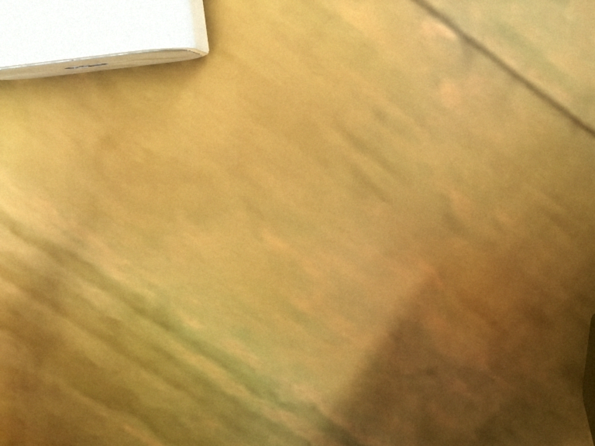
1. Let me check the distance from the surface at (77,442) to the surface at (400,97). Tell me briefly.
~103 mm
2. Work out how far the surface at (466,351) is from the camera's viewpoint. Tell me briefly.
Close to 136 mm.
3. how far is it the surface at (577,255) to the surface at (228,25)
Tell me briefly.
That's roughly 83 mm.
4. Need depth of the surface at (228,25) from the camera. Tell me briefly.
127 mm from the camera.
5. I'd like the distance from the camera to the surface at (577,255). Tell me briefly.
About 131 mm from the camera.
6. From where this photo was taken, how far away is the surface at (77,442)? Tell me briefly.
Depth: 146 mm.
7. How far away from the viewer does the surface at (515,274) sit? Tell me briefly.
Somewhere near 133 mm.
